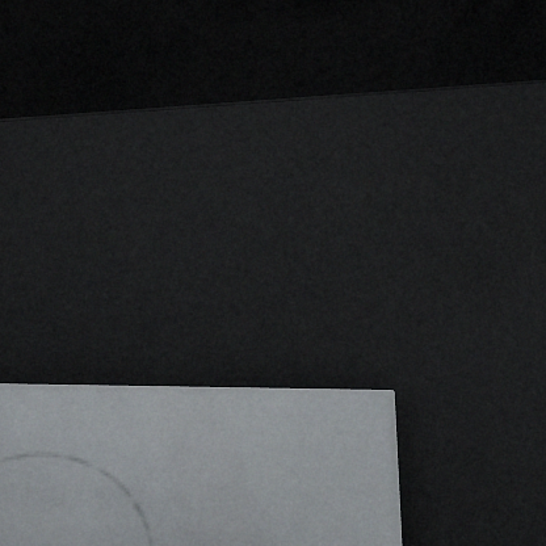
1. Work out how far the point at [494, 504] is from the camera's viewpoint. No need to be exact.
Close to 24 centimeters.
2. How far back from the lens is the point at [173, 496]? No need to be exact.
23 centimeters.
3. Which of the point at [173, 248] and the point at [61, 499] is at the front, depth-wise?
It's the point at [61, 499].
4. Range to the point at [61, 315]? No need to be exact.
Somewhere near 27 centimeters.
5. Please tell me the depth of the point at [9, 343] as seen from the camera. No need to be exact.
The camera is 26 centimeters from the point at [9, 343].
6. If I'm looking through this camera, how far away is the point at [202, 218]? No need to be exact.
Around 29 centimeters.
